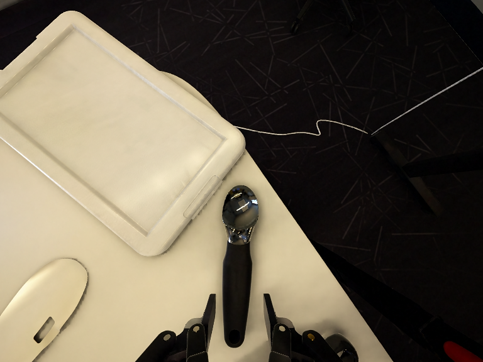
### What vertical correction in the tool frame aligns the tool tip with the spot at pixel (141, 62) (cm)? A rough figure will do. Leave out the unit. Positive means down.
-30

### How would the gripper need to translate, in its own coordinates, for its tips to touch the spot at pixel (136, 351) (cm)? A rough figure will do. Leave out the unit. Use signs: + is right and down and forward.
-13, 8, 3

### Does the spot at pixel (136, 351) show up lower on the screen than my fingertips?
yes

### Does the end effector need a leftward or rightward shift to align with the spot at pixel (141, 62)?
left

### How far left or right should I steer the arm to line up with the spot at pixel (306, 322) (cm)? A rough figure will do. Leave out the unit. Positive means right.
8

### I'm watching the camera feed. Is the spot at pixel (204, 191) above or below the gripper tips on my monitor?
above

